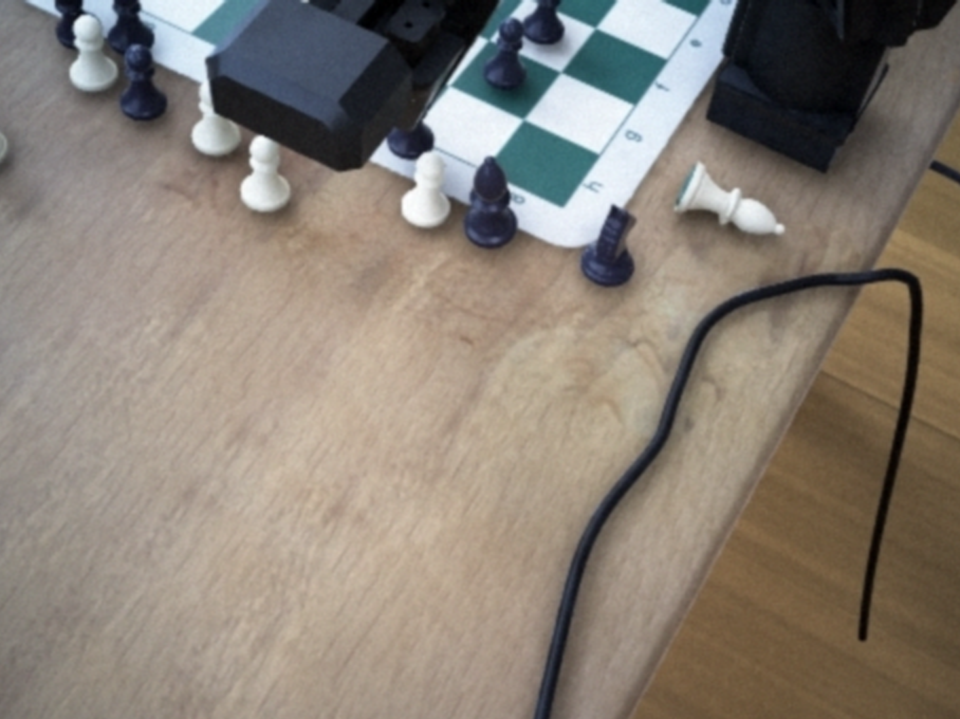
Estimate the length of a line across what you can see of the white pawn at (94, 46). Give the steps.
Physical size ≈ 3.3 cm
Edges: (94, 16), (94, 90)
Size in pixels = 90 - 16 = 74 px
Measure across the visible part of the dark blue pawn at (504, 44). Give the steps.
Physical size ≈ 3.3 cm
Edges: (504, 19), (504, 90)
Size in pixels = 90 - 19 = 71 px
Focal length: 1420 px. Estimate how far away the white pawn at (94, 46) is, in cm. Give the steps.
Distance from the camera = focal length · physical size / size in pixels = 1420 · 3.3 / 74 = 63.3 cm
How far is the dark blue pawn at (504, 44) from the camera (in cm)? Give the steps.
Distance from the camera = focal length · physical size / size in pixels = 1420 · 3.3 / 71 = 66.0 cm
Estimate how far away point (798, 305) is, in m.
0.600
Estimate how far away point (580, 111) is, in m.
0.651
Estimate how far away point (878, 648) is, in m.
1.360
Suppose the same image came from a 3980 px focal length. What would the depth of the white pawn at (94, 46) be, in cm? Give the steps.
Distance from the camera = focal length · physical size / size in pixels = 3980 · 3.3 / 74 = 177.5 cm
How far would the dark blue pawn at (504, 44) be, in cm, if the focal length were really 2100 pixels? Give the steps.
Distance from the camera = focal length · physical size / size in pixels = 2100 · 3.3 / 71 = 97.6 cm
